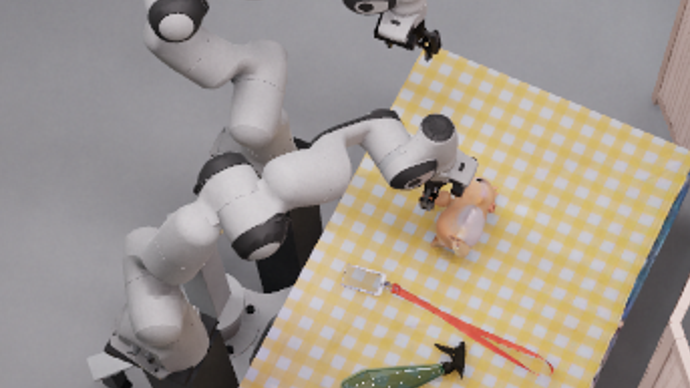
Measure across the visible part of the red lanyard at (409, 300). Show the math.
True size: about 48.1 cm
Opposite edges: (344, 270), (529, 355)
Size in the image = sqrt((529 - 344)^2 + (355 - 270)^2) = 204 px
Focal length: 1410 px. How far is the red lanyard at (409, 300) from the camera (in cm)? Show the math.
Depth = focal length * true size / size in the image = 1410 * 48.1 / 204 = 332.5 cm
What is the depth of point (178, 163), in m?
4.203
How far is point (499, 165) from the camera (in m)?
3.430
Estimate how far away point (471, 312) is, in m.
3.284
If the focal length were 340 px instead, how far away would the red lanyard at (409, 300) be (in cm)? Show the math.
Depth = focal length * true size / size in the image = 340 * 48.1 / 204 = 80.2 cm
